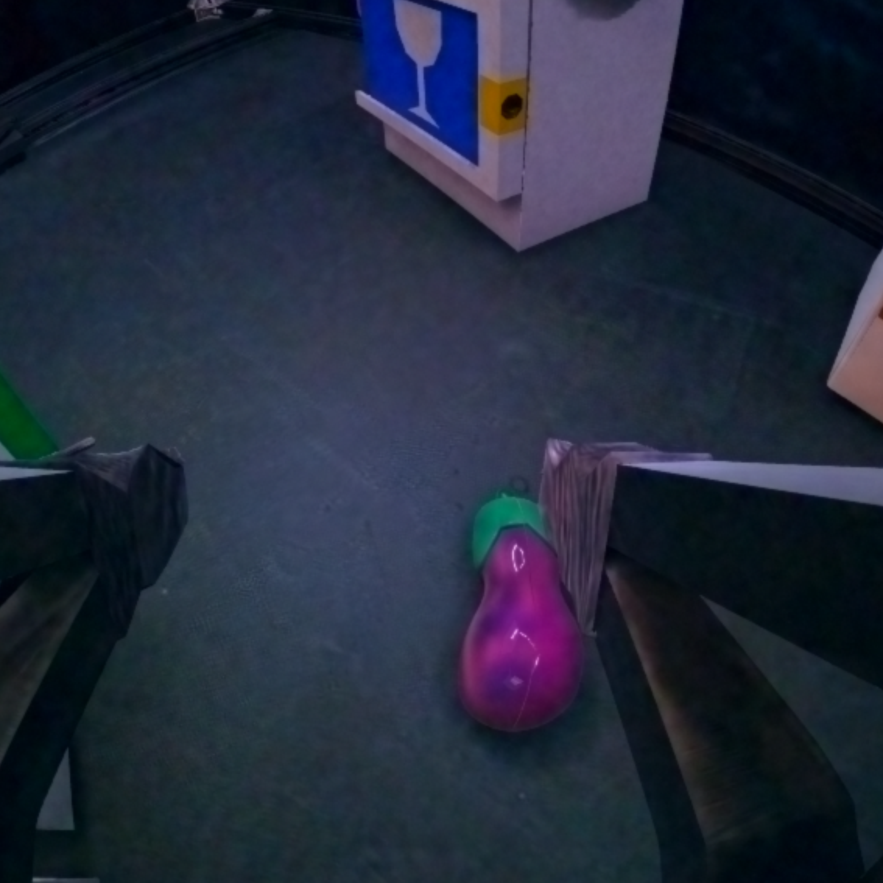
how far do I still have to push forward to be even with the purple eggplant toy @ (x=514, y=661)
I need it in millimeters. 36 millimeters.
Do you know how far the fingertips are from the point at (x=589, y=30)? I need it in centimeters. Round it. 24 centimeters.
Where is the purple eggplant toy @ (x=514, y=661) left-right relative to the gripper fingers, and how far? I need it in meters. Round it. Right: 0.04 meters.
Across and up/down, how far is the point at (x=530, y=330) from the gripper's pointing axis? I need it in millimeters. Right: 63 millimeters, then down: 24 millimeters.
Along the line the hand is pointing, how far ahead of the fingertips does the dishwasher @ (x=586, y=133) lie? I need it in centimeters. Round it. 22 centimeters.
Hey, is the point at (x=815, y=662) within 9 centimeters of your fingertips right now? Nope.
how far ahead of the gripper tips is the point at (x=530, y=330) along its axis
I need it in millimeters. 190 millimeters.
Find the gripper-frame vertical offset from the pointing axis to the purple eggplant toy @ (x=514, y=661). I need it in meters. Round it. Down: 0.08 meters.
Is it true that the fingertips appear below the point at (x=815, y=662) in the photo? Nope.
